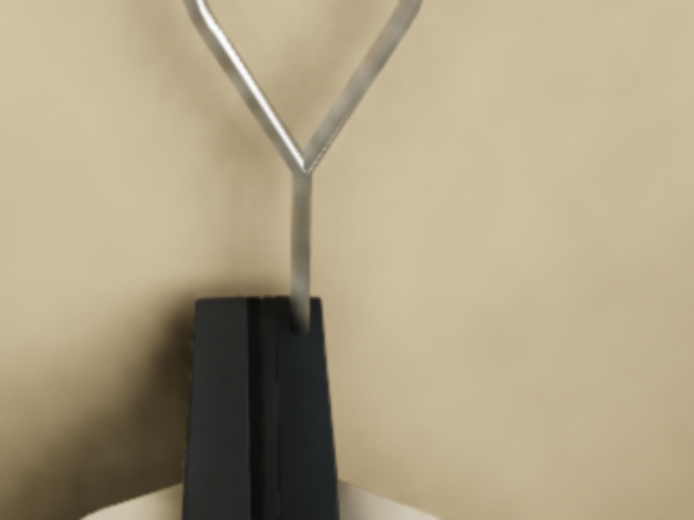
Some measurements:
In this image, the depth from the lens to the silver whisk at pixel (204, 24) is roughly 6.7 cm.
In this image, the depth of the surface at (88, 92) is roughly 8.0 cm.
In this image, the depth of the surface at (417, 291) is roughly 9.8 cm.
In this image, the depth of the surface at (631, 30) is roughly 8.3 cm.
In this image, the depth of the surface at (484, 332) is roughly 10.2 cm.
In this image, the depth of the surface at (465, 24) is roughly 8.1 cm.
